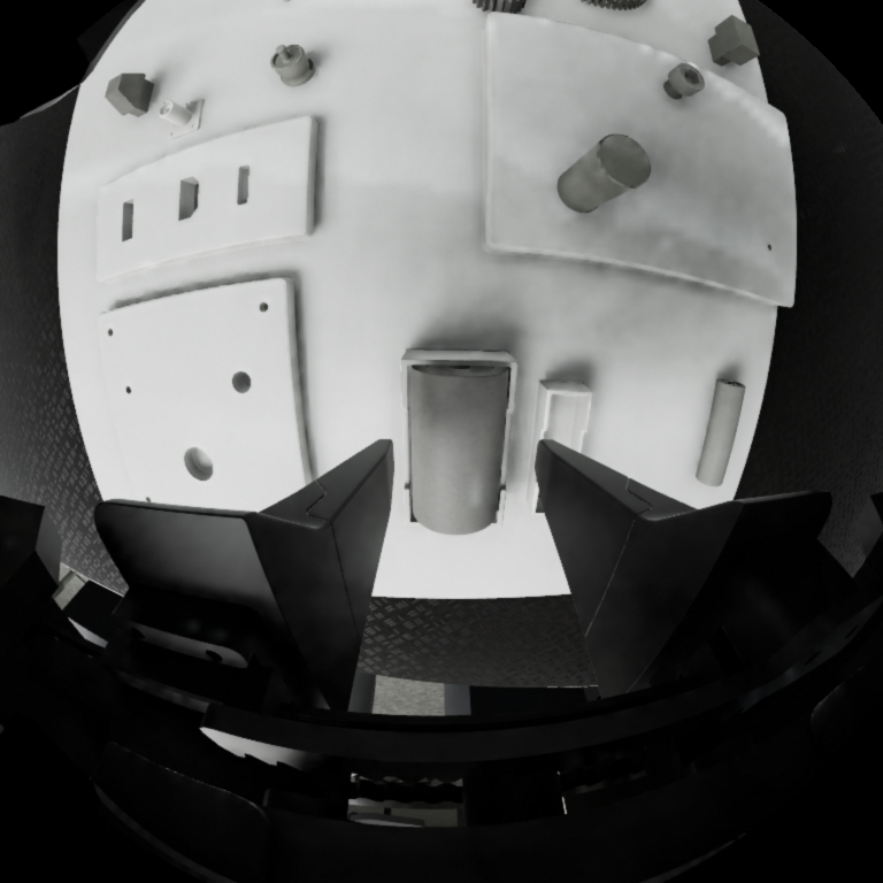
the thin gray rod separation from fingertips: 12.5 centimeters.
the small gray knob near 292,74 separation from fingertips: 15.9 centimeters.
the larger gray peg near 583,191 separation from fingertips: 8.9 centimeters.
